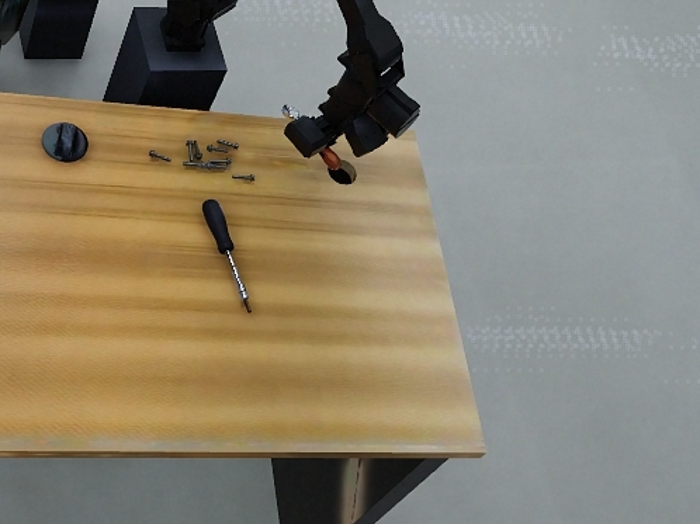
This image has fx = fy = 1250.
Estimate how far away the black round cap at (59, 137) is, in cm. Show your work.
Physical span ≈ 7.3 cm
Endpoints: (48, 126), (80, 158)
Span in the image = √((80 - 48)² + (158 - 126)²) = 45 px
Depth = focal length · physical span / span in the image = 1250 · 7.3 / 45 = 202.8 cm
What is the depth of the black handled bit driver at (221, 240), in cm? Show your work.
Physical span ≈ 17.2 cm
Endpoints: (208, 199), (242, 300)
Span in the image = √((242 - 208)² + (300 - 199)²) = 107 px
Depth = focal length · physical span / span in the image = 1250 · 17.2 / 107 = 200.9 cm
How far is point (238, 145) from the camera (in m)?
2.054
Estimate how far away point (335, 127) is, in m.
1.983
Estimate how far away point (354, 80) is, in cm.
189.8
